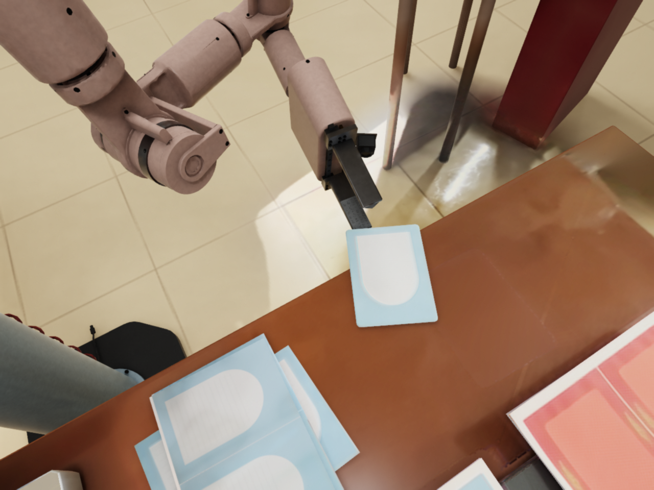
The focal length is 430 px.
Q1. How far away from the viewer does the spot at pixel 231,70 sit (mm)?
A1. 563 mm

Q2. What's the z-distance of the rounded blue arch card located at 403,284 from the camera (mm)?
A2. 531 mm

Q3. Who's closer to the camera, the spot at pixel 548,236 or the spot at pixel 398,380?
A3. the spot at pixel 398,380

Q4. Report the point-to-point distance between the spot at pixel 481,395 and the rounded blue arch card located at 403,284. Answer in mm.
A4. 152 mm

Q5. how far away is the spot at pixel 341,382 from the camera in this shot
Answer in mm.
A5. 478 mm

